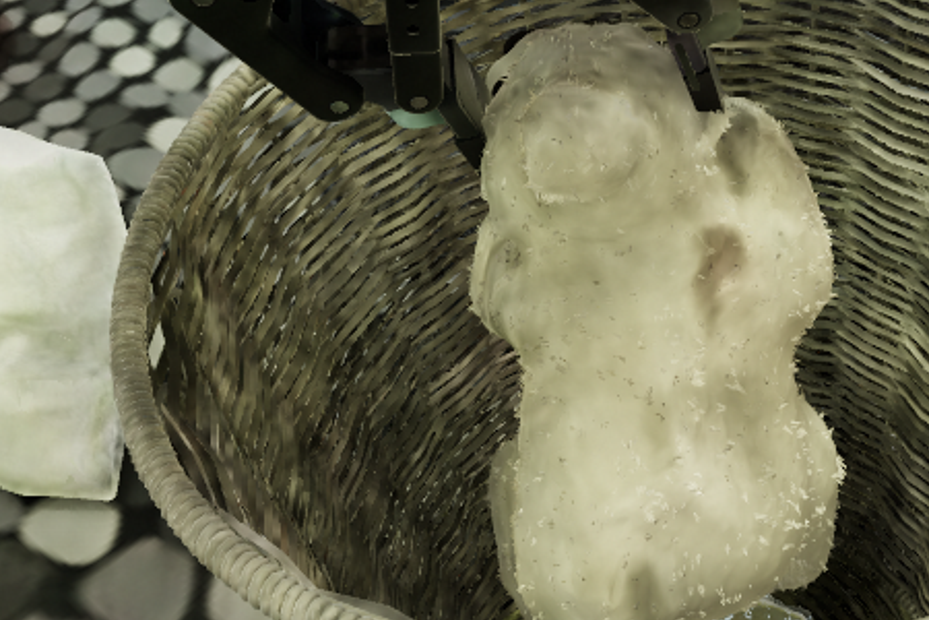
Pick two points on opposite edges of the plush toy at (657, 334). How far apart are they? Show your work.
Physical size ~ 8.1 cm
Edges: (510, 344), (813, 325)
Size in pixels = sqrt((813 - 510)**2 + (344 - 325)**2) = 304 px
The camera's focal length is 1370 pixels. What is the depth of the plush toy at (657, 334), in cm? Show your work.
Distance from the camera = focal length * physical size / size in pixels = 1370 * 8.1 / 304 = 36.5 cm
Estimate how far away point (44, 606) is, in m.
0.568
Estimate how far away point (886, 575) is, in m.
0.545
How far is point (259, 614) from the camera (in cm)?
56.9
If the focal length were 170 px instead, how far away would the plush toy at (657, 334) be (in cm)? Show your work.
Distance from the camera = focal length * physical size / size in pixels = 170 * 8.1 / 304 = 4.5 cm
